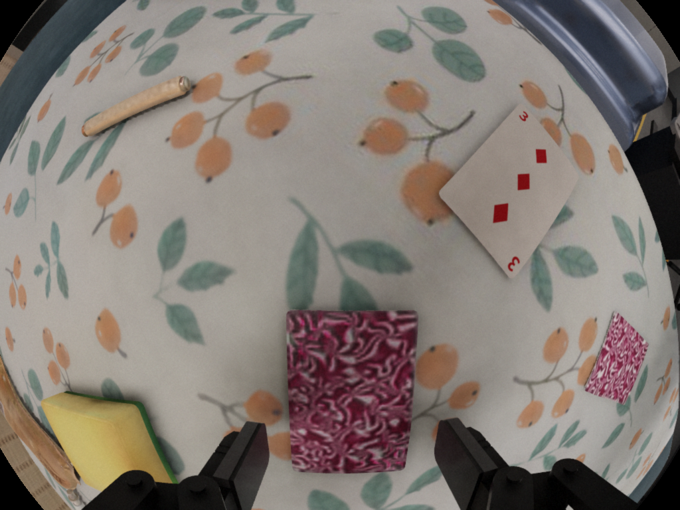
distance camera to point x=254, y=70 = 11.6 cm.
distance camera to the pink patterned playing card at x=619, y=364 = 10.8 cm.
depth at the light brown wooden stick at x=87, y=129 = 10.4 cm.
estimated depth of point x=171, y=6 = 11.9 cm.
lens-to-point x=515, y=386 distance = 11.0 cm.
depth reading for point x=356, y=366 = 10.8 cm.
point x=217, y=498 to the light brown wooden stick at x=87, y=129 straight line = 20.2 cm.
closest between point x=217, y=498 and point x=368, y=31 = Point x=217, y=498.
